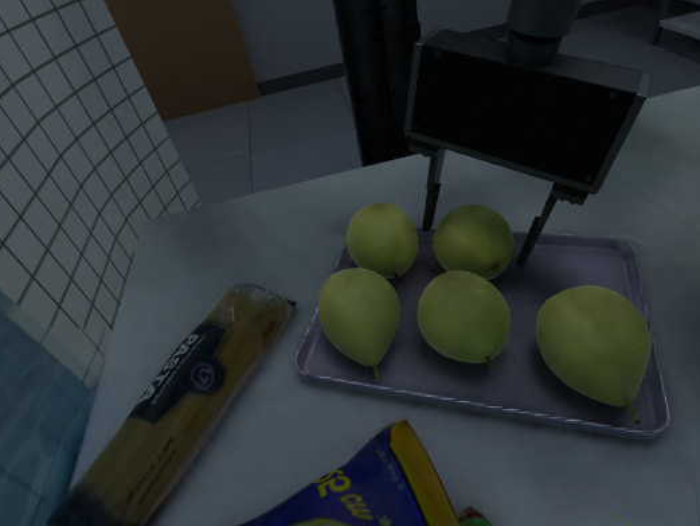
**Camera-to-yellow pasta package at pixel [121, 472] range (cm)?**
34.3 cm or so.

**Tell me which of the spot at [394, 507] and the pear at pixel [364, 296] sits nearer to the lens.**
The spot at [394, 507] is closer to the camera.

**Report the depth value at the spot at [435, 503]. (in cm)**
Roughly 28.6 cm from the viewpoint.

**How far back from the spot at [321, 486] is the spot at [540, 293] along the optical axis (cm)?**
Around 14.4 cm, I think.

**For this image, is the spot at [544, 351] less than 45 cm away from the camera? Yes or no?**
Yes.

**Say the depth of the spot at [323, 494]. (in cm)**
It's 28.9 cm away.

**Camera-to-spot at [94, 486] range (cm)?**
It's roughly 34.2 cm from the lens.

